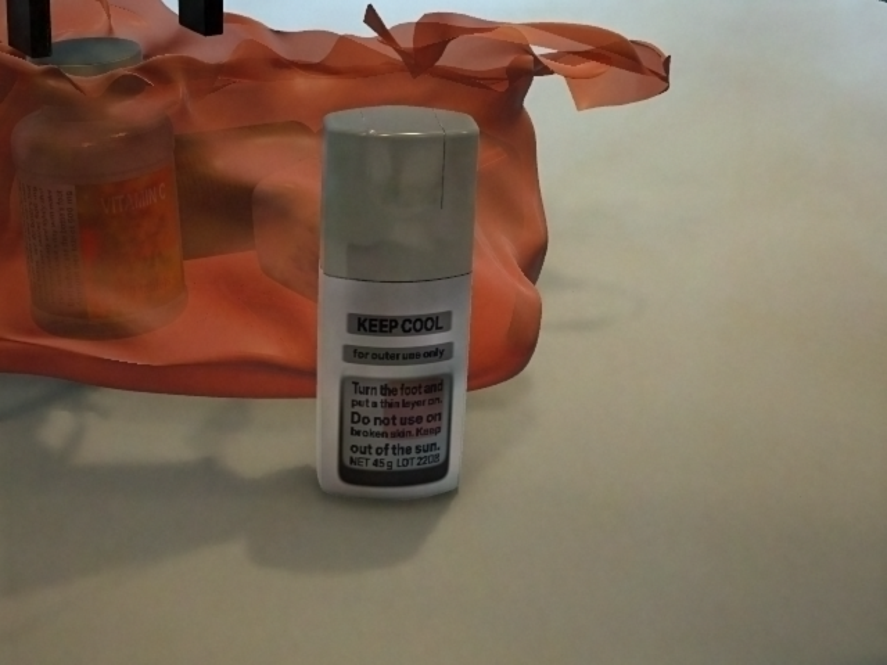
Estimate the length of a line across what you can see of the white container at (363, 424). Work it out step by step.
Actual size ≈ 4.6 cm
Edge pixels: (317, 378), (466, 385)
Size in pixels = sqrt((466 - 317)^2 + (385 - 378)^2) = 149 px
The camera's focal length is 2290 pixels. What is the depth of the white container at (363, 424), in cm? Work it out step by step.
Depth = focal length * actual size / size in pixels = 2290 * 4.6 / 149 = 70.7 cm
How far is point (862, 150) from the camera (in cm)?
106.2
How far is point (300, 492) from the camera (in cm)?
71.3
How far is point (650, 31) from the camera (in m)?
1.242
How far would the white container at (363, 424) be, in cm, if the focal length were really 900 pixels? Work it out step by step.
Depth = focal length * actual size / size in pixels = 900 * 4.6 / 149 = 27.8 cm
